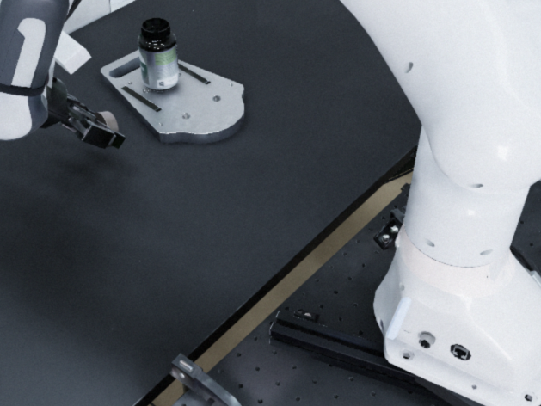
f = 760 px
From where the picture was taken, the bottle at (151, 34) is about 1.23 m away.
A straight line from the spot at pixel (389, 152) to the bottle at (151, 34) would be 0.43 m long.
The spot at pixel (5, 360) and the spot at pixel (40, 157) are 0.38 m apart.
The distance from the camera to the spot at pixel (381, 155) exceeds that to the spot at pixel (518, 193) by 0.52 m.
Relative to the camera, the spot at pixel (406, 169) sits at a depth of 2.30 m.
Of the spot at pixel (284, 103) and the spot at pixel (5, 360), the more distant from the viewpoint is the spot at pixel (284, 103).
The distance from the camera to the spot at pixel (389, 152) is 1.23 m.
